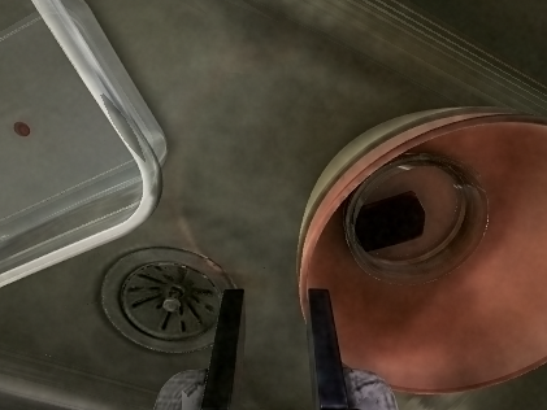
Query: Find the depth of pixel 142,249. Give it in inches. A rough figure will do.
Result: around 10 in
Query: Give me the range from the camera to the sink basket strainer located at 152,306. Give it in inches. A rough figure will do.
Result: around 11 in
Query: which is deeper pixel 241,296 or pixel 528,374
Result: pixel 528,374
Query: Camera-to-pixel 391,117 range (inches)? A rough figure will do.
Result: around 8 in
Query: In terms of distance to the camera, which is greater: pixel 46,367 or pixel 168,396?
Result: pixel 46,367
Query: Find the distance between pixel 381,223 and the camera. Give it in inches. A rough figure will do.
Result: around 8 in
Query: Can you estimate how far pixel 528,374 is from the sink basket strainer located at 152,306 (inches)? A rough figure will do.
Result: around 12 in
